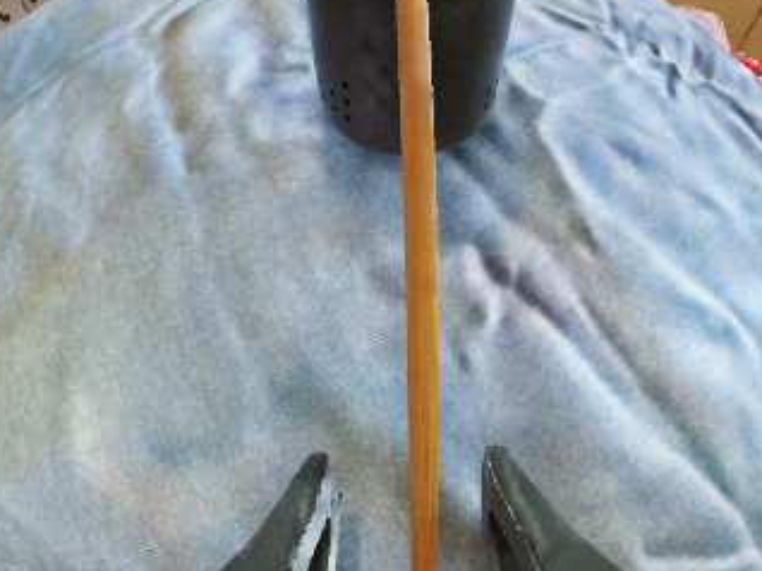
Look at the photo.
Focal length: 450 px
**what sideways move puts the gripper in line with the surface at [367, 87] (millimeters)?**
Left 11 mm.

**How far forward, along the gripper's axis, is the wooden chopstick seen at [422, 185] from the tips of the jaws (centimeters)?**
1.9 cm.

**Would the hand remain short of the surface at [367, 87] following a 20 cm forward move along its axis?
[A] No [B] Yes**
[A]

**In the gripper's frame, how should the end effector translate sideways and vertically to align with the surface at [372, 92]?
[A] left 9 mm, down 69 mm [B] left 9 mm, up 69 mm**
[B]

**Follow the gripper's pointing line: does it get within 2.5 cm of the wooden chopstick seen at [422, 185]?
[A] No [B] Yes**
[A]

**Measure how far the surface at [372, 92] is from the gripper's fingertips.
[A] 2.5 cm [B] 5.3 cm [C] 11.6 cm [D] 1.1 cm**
[C]

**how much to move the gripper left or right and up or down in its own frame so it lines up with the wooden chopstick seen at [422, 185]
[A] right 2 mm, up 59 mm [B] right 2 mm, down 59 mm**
[A]

